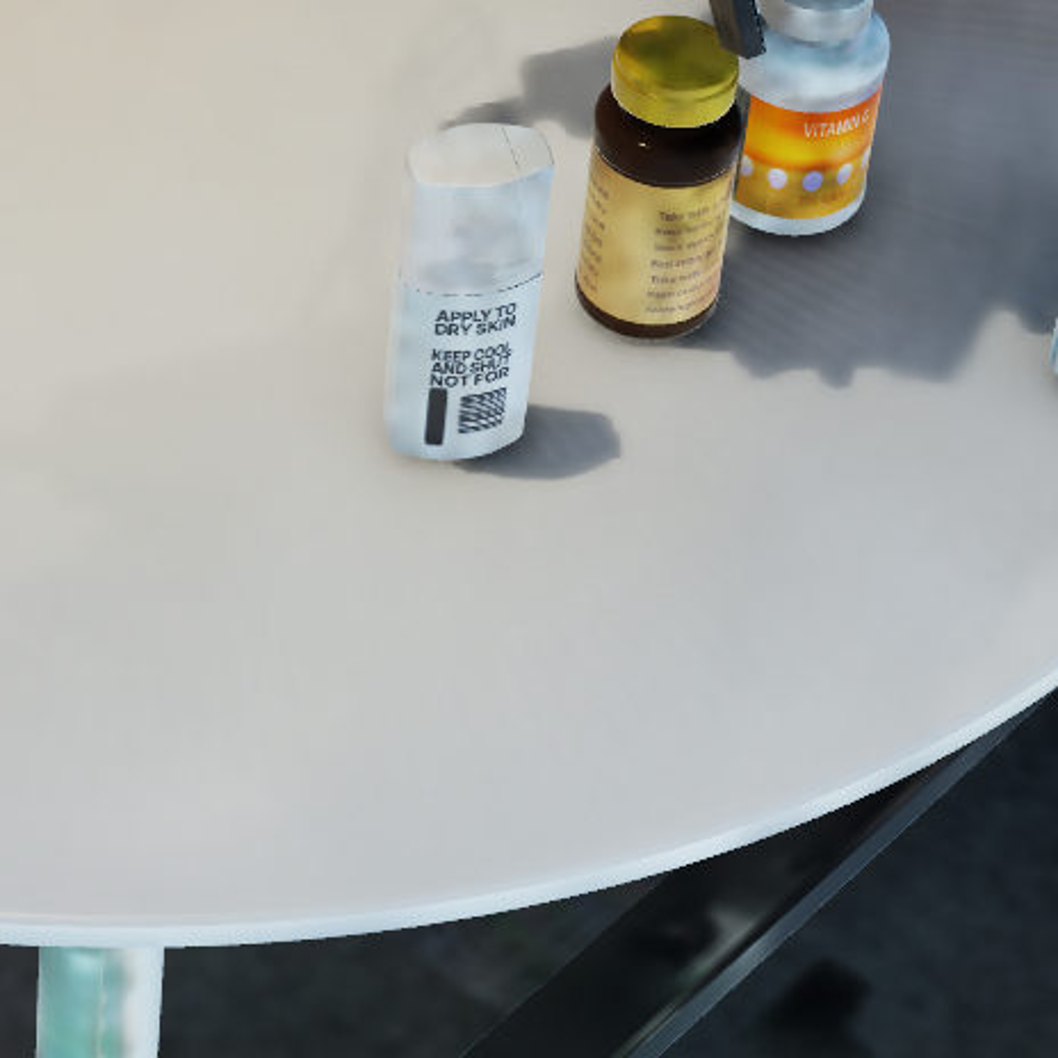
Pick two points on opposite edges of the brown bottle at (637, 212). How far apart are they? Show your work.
Real size ≈ 4.8 cm
Opposite edges: (584, 205), (726, 226)
Apparent size = √((726 − 584)² + (226 − 205)²) = 144 px
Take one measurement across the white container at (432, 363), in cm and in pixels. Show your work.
Real size ≈ 4.6 cm
Opposite edges: (388, 356), (531, 369)
Apparent size = √((531 − 388)² + (369 − 356)²) = 144 px
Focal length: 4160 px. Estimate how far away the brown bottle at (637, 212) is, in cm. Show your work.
Depth = focal length × real size ÷ apparent size = 4160 × 4.8 ÷ 144 = 138.7 cm
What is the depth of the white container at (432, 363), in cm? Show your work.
Depth = focal length × real size ÷ apparent size = 4160 × 4.6 ÷ 144 = 132.9 cm
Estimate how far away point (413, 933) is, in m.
2.55
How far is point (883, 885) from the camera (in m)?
2.63
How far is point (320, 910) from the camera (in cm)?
120.0
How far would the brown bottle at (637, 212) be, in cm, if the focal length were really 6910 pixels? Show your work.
Depth = focal length × real size ÷ apparent size = 6910 × 4.8 ÷ 144 = 230.3 cm
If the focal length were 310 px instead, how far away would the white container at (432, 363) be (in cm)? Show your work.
Depth = focal length × real size ÷ apparent size = 310 × 4.6 ÷ 144 = 9.9 cm
